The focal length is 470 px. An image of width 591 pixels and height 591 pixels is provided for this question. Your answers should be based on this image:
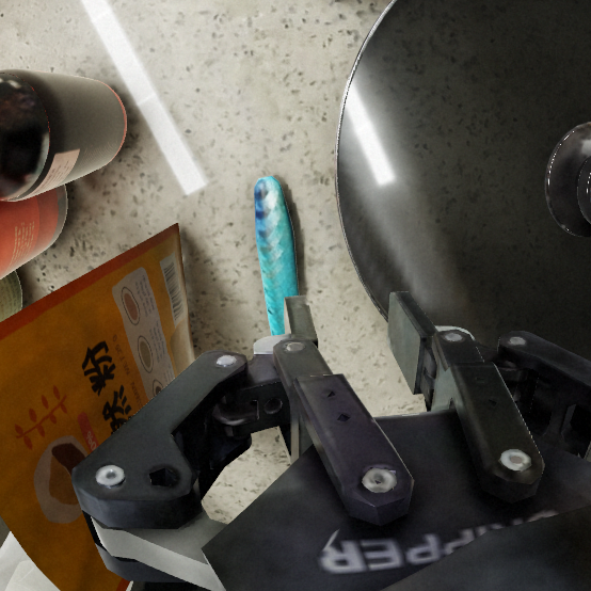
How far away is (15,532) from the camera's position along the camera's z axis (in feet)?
0.368

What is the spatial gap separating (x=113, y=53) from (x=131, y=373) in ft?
0.524

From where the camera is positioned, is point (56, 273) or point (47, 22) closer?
point (47, 22)

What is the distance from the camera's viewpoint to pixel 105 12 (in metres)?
0.197

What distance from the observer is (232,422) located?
0.397ft

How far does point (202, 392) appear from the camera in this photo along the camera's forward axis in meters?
0.105

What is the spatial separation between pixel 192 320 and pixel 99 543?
0.186 meters

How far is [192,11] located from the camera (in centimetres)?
19.9

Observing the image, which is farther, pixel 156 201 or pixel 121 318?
pixel 156 201

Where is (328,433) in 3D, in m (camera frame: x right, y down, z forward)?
(0.006, 0.026, 0.085)

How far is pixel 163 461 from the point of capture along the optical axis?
82mm

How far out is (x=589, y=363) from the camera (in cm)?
10.9

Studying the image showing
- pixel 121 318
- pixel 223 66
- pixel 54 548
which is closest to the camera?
pixel 54 548

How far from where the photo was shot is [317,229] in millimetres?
243

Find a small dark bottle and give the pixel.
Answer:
(86, 123)

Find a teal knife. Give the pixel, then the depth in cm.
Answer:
(270, 250), 23.2 cm

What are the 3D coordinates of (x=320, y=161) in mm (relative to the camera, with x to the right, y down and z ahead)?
(13, -67, 229)

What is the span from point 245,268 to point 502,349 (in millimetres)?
156

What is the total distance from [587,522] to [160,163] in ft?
0.765
